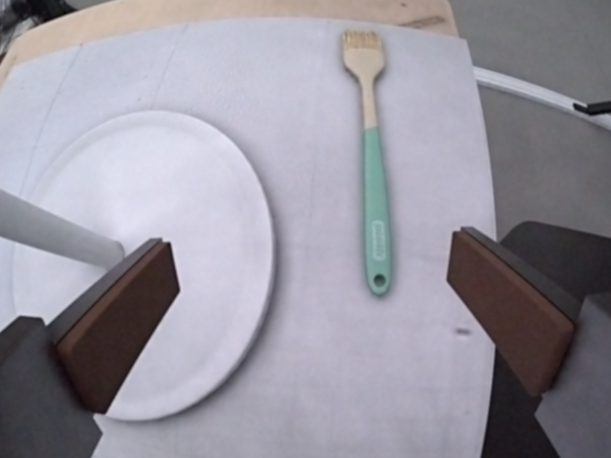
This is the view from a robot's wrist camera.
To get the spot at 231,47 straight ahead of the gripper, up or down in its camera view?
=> Up.
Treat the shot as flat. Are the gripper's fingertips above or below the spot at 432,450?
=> Above.
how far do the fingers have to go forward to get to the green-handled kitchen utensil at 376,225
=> 10.0 centimetres.
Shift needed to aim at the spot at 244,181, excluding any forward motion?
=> Left by 3.8 centimetres, then up by 0.1 centimetres.
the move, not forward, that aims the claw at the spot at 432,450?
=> Right by 7.3 centimetres, then down by 14.0 centimetres.
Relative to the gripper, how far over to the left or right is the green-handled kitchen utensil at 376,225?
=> Right by 3.8 centimetres.
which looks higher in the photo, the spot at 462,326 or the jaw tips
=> The jaw tips.
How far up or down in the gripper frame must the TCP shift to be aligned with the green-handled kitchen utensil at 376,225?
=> Down by 2.2 centimetres.
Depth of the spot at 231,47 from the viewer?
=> 22.4 centimetres.
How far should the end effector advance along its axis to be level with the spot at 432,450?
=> 3.1 centimetres.
